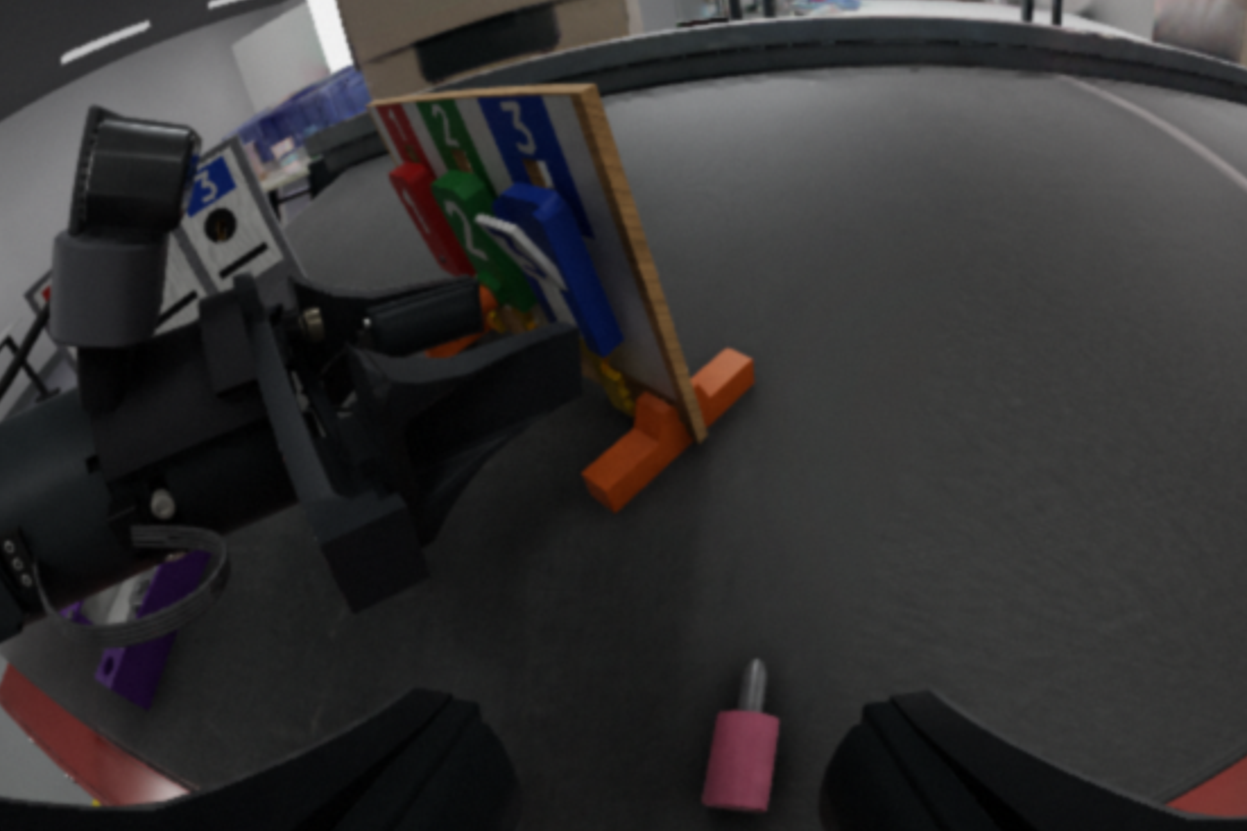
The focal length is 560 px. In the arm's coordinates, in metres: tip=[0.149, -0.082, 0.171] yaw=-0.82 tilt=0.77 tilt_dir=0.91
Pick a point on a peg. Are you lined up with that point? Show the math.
Peg: at (741, 743)
Where the gripper would land if it went straight down: (729, 815)
Offset right in the image ~ 0.005 m
Offset up in the image ~ 0.021 m
Image right, in the arm's axes = (cos(yaw), sin(yaw)) = (cos(-0.82), sin(-0.82)) = (0.682, -0.731)
Image up, in the arm's axes = (-sin(yaw), cos(yaw)) = (0.731, 0.682)
Move = offset right * image right + offset up * image up = 0.005 * (0.682, -0.731) + 0.021 * (0.731, 0.682) = (0.019, 0.011) m
Target = tip + move = (0.149, -0.082) + (0.019, 0.011) = (0.168, -0.071) m
Distance to move = sqrt(0.019**2 + 0.011**2) = 0.022 m
Lined up (within 0.02 m)? 0.022 >= 0.02, so no
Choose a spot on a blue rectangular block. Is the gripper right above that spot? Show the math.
Blue rectangular block: at (528, 220)
Where the gripper would land if it went straight down: (729, 815)
Offset right in the image ~ -0.050 m
Offset up in the image ~ 0.163 m
Image right, in the arm's axes = (cos(yaw), sin(yaw)) = (cos(-0.82), sin(-0.82)) = (0.682, -0.731)
Image up, in the arm's axes = (-sin(yaw), cos(yaw)) = (0.731, 0.682)
Move = offset right * image right + offset up * image up = -0.050 * (0.682, -0.731) + 0.163 * (0.731, 0.682) = (0.085, 0.148) m
Target = tip + move = (0.149, -0.082) + (0.085, 0.148) = (0.234, 0.066) m
Distance to move = sqrt(0.085**2 + 0.148**2) = 0.171 m
Lined up (within 0.02 m)? 0.171 >= 0.02, so no
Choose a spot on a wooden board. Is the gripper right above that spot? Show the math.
Wooden board: at (535, 116)
Where the gripper would land if it went straight down: (729, 815)
Offset right in the image ~ -0.036 m
Offset up in the image ~ 0.158 m
Image right, in the arm's axes = (cos(yaw), sin(yaw)) = (cos(-0.82), sin(-0.82)) = (0.682, -0.731)
Image up, in the arm's axes = (-sin(yaw), cos(yaw)) = (0.731, 0.682)
Move = offset right * image right + offset up * image up = -0.036 * (0.682, -0.731) + 0.158 * (0.731, 0.682) = (0.091, 0.134) m
Target = tip + move = (0.149, -0.082) + (0.091, 0.134) = (0.240, 0.052) m
Distance to move = sqrt(0.091**2 + 0.134**2) = 0.162 m
Lined up (within 0.02 m)? 0.162 >= 0.02, so no
